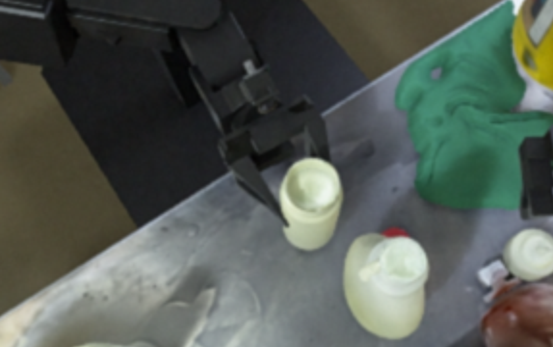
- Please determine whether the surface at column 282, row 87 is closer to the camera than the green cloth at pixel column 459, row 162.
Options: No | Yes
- No
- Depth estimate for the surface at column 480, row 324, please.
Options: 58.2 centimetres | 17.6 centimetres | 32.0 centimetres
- 58.2 centimetres
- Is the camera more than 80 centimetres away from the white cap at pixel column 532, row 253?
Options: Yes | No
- No
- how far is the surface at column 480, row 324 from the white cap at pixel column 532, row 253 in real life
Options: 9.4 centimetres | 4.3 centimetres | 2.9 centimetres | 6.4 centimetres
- 9.4 centimetres
